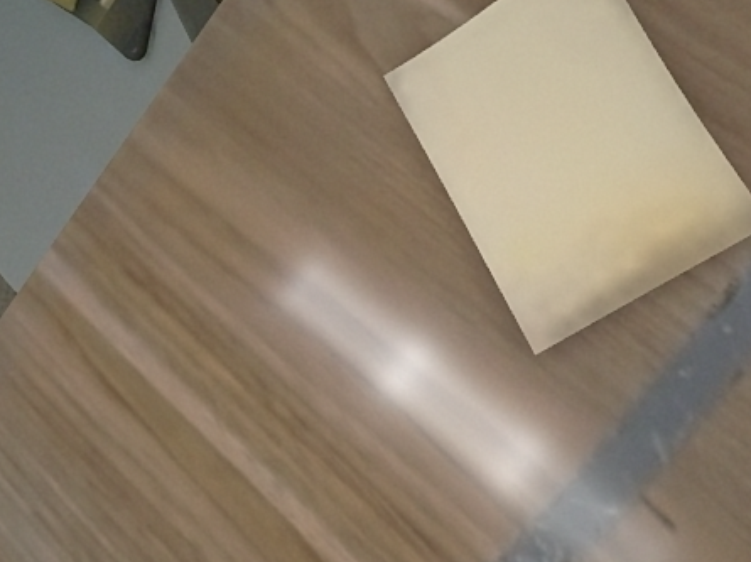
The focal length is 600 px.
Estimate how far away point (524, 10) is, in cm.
19.7
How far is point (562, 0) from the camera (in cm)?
19.4
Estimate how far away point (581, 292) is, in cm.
18.6
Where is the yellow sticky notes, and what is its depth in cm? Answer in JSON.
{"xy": [586, 130], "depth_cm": 19.0}
